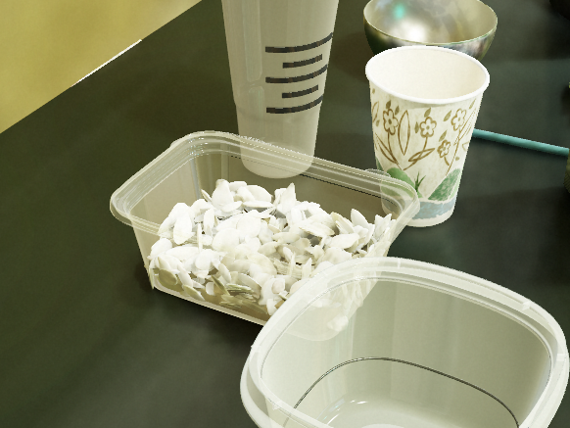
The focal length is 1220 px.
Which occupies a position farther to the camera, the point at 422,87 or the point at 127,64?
the point at 127,64

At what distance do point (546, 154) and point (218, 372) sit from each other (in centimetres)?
37.9

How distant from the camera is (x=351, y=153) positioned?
3.263 ft

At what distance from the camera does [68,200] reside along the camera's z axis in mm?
927

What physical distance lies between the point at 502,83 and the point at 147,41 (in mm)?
338

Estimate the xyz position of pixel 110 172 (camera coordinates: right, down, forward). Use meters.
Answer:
(-0.138, -0.032, 0.961)

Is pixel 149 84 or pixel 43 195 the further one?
pixel 149 84

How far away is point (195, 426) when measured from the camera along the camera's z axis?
28.39 inches

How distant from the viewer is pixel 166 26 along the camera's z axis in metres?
1.20

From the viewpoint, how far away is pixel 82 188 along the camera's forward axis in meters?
0.94

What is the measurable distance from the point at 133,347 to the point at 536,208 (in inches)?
13.26

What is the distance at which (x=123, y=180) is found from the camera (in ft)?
3.12

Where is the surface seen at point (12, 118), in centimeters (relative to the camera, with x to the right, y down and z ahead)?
(-23.1, -8.1, 103.2)

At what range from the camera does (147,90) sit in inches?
42.54

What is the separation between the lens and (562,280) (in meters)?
0.85

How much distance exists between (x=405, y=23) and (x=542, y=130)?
0.18 m

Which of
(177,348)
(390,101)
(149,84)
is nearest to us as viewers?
(177,348)
